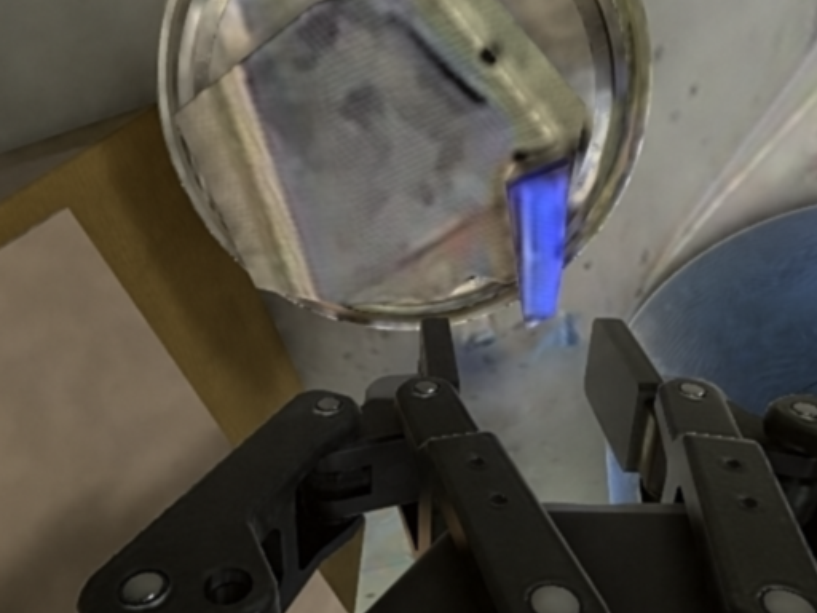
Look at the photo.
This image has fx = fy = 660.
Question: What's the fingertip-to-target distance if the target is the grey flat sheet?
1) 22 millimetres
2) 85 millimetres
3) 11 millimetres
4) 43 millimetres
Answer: 2

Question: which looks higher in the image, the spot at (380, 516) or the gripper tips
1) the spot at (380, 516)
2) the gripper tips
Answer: 2

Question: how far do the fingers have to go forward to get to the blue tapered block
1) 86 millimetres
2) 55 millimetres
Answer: 2

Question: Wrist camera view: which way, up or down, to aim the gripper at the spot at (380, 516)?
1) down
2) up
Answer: 1

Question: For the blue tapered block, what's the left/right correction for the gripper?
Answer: right 14 millimetres

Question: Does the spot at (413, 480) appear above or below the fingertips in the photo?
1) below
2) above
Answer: 1

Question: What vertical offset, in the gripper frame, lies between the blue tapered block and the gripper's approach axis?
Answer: up 12 millimetres

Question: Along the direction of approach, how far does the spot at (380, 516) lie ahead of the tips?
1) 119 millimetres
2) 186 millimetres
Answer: 2

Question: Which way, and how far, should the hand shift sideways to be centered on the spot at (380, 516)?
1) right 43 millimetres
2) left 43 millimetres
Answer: 2

